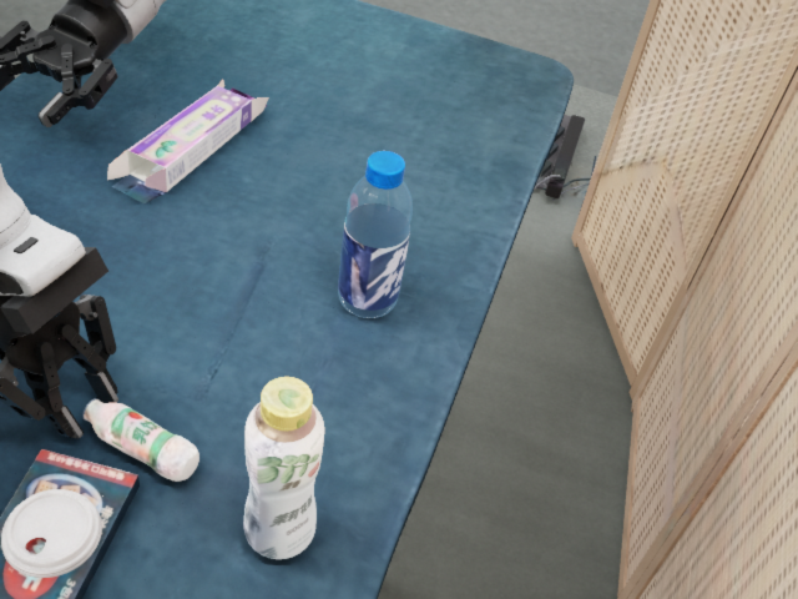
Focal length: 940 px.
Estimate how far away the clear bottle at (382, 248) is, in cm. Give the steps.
Physical size ≈ 6.9 cm
Opposite edges: (341, 243), (406, 252)
Size in the image = √((406 - 341)² + (252 - 243)²) = 66 px
Distance from the camera = focal length · physical size / size in the image = 940 · 6.9 / 66 = 98.3 cm
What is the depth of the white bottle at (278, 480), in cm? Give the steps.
Physical size ≈ 5.3 cm
Opposite edges: (249, 480), (315, 481)
Size in the image = √((315 - 249)² + (481 - 480)²) = 66 px
Distance from the camera = focal length · physical size / size in the image = 940 · 5.3 / 66 = 75.5 cm
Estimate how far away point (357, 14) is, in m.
1.500
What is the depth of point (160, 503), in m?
0.874
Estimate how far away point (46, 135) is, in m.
1.208
